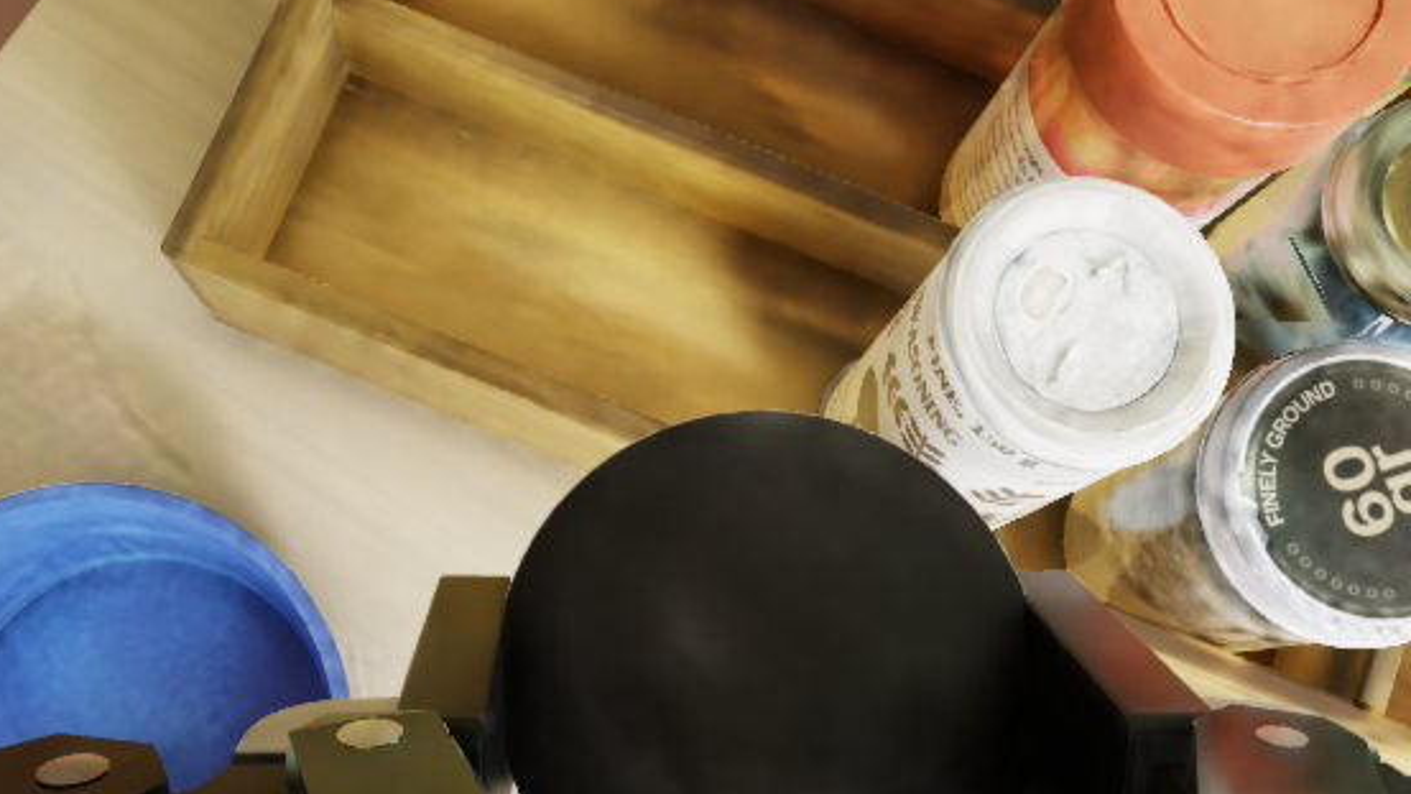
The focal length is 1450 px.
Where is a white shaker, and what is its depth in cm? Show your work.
Position in the image: (1034, 302)
Edges: (939, 263), (1160, 452)
Span in pixels = √((1160 - 939)² + (452 - 263)²) = 291 px
True span ≈ 4.7 cm
Distance = focal length · true span / span in pixels = 1450 · 4.7 / 291 = 23.4 cm
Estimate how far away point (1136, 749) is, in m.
0.109
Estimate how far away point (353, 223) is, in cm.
34.6
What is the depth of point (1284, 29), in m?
0.240
